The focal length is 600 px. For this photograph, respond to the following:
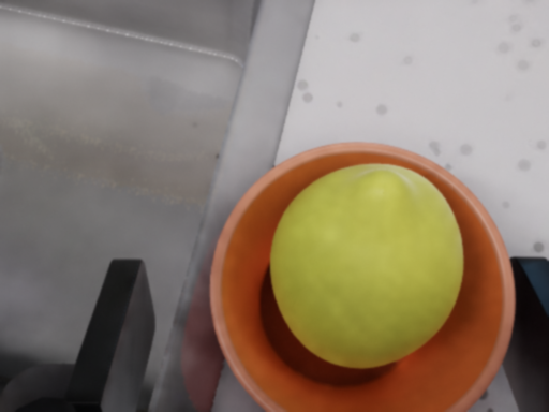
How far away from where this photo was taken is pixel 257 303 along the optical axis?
0.488 feet

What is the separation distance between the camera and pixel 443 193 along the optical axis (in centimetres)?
12.2

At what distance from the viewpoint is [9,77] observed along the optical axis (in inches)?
9.46

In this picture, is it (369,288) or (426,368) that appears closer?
(369,288)

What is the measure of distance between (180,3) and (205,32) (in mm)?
16

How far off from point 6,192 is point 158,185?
5.8 cm

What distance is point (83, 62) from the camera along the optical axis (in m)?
0.24

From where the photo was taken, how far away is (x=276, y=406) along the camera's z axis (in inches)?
4.28

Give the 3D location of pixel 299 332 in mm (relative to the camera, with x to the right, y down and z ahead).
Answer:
(5, 24, 116)

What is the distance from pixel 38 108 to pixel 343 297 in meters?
0.18

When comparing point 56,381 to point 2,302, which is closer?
point 56,381

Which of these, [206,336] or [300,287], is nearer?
[300,287]

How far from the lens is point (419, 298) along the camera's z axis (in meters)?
0.10

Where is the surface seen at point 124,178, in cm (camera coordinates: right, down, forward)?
(-5.7, -1.0, 23.0)

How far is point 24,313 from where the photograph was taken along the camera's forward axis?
0.22 m

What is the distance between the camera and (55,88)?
0.785ft

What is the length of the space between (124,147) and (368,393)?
14.1cm
